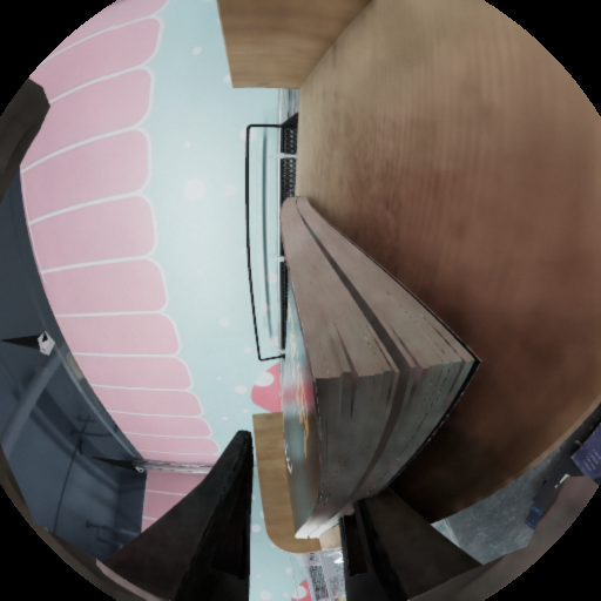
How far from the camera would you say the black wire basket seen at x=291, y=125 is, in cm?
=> 23.9 cm
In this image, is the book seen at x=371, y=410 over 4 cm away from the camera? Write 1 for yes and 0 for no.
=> 0
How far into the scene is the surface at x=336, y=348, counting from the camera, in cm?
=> 2.5 cm
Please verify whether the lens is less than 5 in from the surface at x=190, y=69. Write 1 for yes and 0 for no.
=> 0
